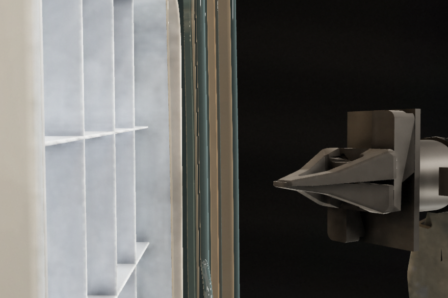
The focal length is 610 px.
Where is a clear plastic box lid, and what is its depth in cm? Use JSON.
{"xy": [193, 16], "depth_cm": 9.3}
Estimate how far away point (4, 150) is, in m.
0.10
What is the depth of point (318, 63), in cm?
125.1
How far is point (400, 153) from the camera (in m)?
0.42
